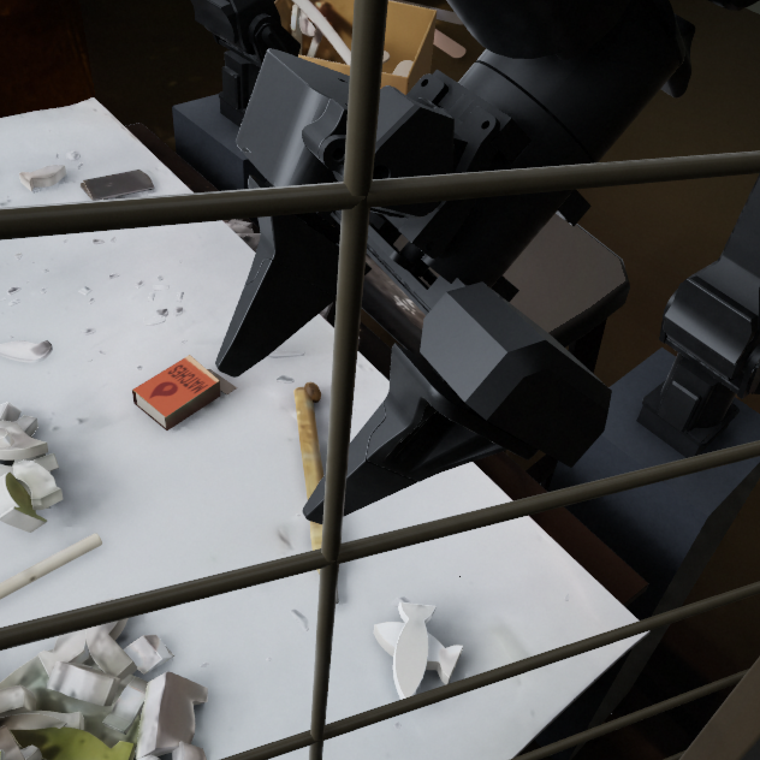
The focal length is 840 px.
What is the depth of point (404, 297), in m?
0.832
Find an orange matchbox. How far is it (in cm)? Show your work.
Pixel: (191, 376)
Edge pixels: (145, 412), (213, 371)
Apparent size = √((213 - 145)² + (412 - 371)²) = 79 px
True size ≈ 5.8 cm
Distance = focal length × true size / apparent size = 840 × 5.8 / 79 = 61.7 cm
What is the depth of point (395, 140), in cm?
22.7
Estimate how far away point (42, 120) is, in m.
0.919
